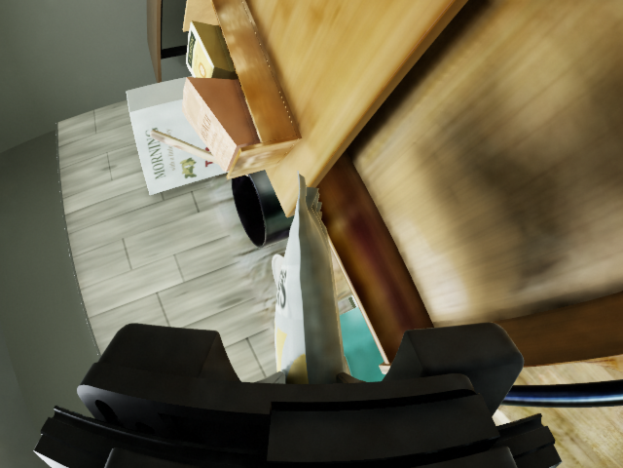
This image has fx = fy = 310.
distance left right from fingers to the wooden stick? Just about 17.8 centimetres to the left.
Is the wooden caddy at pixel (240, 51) or the pink box at pixel (212, 102) nearer my end effector? It would be the pink box.
How far is the wooden stick beyond where the jaws currently end, along the gripper axis? About 27.1 centimetres.
